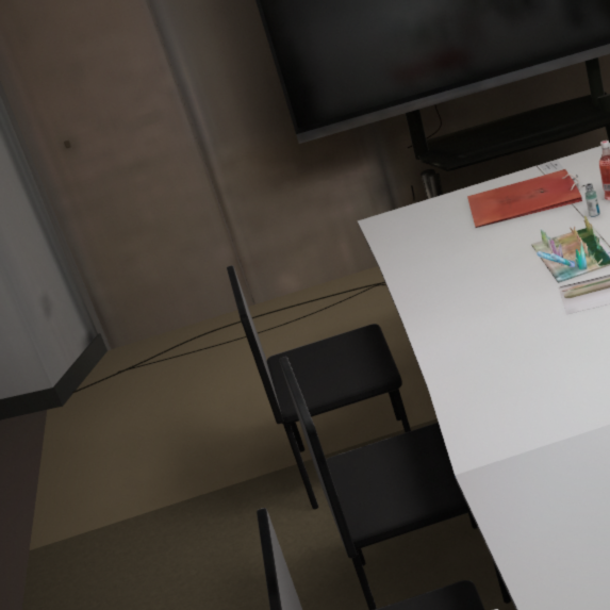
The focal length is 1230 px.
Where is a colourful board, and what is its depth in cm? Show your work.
Location: (577, 248)
Opposite edges: (540, 258), (601, 238)
Size in the image = sqrt((601 - 540)**2 + (258 - 238)**2) = 64 px
Real size ~ 21.1 cm
Depth = focal length * real size / size in the image = 1230 * 21.1 / 64 = 405.5 cm
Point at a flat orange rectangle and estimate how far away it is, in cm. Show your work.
Location: (559, 195)
Opposite edges: (470, 211), (579, 183)
Size in the image = sqrt((579 - 470)**2 + (211 - 183)**2) = 113 px
Real size ~ 41.1 cm
Depth = focal length * real size / size in the image = 1230 * 41.1 / 113 = 447.4 cm
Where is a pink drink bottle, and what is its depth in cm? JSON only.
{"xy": [609, 165], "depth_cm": 432.2}
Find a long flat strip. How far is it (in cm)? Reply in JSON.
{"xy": [597, 287], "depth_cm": 384.0}
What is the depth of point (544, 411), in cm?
333.6
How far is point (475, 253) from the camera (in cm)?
428.8
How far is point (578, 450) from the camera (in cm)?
314.3
